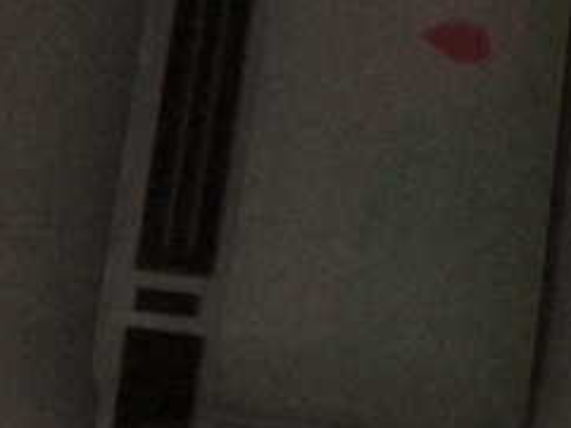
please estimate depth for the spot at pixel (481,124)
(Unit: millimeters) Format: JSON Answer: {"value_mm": 372}
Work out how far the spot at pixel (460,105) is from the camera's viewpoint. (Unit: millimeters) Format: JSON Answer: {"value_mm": 372}
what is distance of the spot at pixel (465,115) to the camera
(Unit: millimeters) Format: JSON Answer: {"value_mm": 372}
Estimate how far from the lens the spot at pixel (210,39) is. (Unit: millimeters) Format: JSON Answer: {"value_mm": 372}
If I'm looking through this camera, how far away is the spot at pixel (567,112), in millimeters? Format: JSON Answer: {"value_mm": 390}
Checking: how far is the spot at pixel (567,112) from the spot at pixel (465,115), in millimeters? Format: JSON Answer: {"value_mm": 22}
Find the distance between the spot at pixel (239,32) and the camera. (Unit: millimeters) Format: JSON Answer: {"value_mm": 373}
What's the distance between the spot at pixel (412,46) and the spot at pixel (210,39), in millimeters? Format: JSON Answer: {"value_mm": 20}
